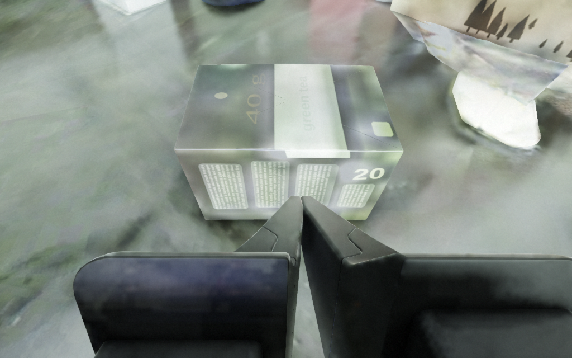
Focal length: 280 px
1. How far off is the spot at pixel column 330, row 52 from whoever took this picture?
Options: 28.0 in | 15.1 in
15.1 in
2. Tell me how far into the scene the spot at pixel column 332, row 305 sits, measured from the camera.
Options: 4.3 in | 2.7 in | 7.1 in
2.7 in
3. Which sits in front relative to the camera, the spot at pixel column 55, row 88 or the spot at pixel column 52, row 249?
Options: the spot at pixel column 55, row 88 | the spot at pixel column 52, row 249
the spot at pixel column 52, row 249
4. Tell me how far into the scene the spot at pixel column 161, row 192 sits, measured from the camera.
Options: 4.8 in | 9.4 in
9.4 in
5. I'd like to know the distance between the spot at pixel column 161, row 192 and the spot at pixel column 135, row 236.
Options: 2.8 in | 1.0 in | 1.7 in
1.7 in
